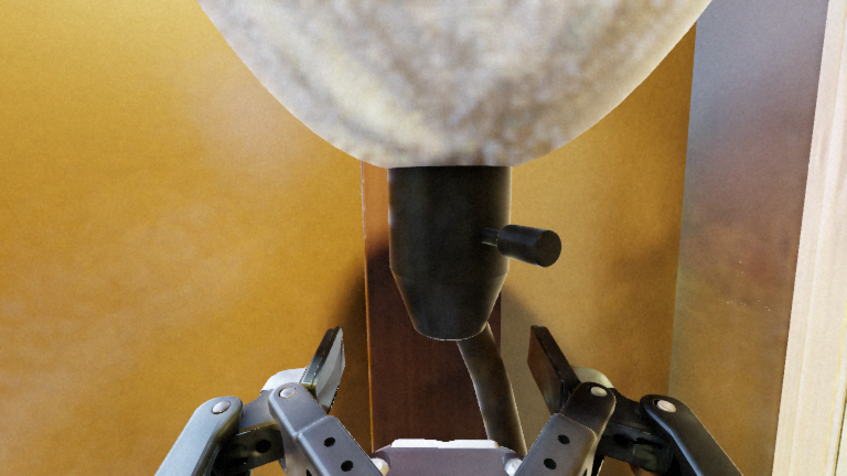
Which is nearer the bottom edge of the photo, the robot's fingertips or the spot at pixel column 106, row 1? the robot's fingertips
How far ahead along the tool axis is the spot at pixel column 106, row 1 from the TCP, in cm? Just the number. 18.2
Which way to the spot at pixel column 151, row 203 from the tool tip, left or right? left
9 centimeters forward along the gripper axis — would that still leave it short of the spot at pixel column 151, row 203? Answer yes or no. yes
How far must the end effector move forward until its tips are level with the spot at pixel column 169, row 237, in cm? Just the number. 15.8
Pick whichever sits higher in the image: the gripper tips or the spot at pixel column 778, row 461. the gripper tips
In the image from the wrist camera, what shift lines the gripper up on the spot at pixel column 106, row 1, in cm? 26.8 to the left / 19.6 up
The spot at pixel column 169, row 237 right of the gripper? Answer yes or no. no
